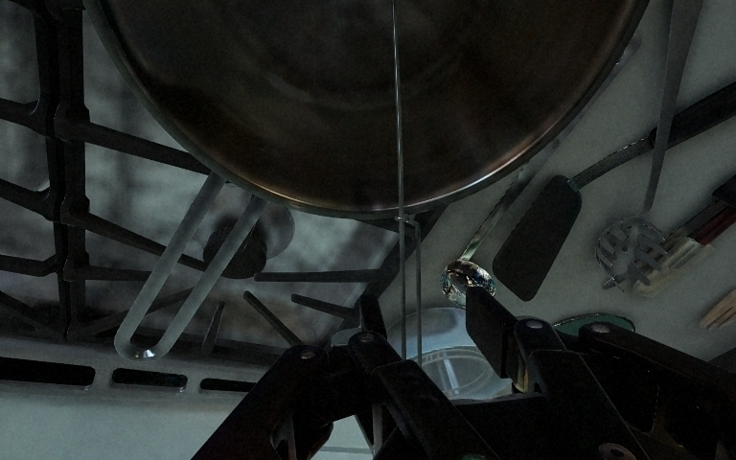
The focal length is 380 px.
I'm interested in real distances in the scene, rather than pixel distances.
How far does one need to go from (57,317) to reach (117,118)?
0.21 m

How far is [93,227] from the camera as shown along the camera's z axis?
28.7 centimetres

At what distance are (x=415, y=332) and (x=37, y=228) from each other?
40.9cm

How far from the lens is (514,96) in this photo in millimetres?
171

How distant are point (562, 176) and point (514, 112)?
217 millimetres

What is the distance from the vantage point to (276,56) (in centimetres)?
21.3

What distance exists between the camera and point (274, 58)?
0.699 feet

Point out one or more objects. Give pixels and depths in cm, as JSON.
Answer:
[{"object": "scraper", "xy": [679, 252], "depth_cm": 42.5}, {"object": "dark-handled utensil", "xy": [728, 187], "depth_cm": 37.0}, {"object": "black spatula", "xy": [563, 195], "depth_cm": 35.9}, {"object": "pasta server", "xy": [680, 30], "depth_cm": 26.3}]

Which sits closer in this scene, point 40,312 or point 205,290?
point 205,290

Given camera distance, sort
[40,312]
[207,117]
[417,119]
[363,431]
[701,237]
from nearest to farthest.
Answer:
[363,431] → [207,117] → [417,119] → [40,312] → [701,237]

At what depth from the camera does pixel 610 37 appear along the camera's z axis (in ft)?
0.43

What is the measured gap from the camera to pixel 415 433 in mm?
74

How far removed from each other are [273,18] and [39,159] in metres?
0.26

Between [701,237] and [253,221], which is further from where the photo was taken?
[701,237]

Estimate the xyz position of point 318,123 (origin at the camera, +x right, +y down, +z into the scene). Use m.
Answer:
(-0.027, -0.059, 0.209)

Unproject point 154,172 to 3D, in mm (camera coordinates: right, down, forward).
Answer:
(-196, -53, 347)

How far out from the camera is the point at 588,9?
0.14 metres

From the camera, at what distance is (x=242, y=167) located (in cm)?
15.4
